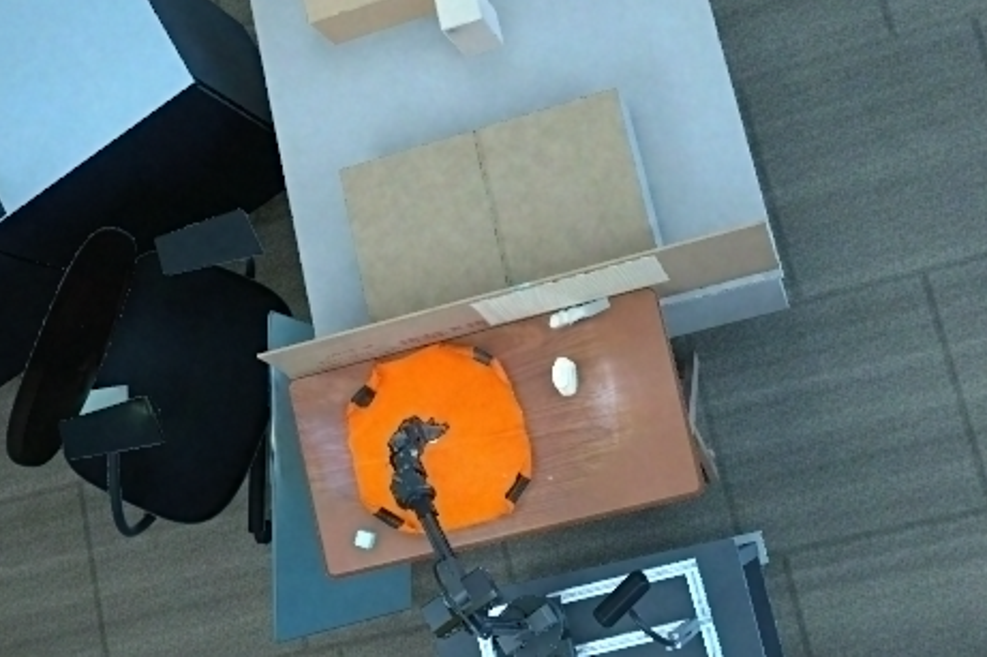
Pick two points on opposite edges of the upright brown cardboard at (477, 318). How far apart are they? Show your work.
Actual span ≈ 84.6 cm
Endpoints: (279, 370), (772, 243)
Span in pixels = √((772 - 279)² + (370 - 243)²) = 509 px
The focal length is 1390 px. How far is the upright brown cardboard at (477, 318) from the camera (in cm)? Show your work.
Distance from the camera = focal length × actual span / span in pixels = 1390 × 84.6 / 509 = 231.0 cm
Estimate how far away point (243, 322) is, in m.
2.711
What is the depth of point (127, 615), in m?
3.283
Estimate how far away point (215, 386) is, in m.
2.706
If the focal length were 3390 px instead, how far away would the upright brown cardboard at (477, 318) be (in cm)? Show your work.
Distance from the camera = focal length × actual span / span in pixels = 3390 × 84.6 / 509 = 563.4 cm
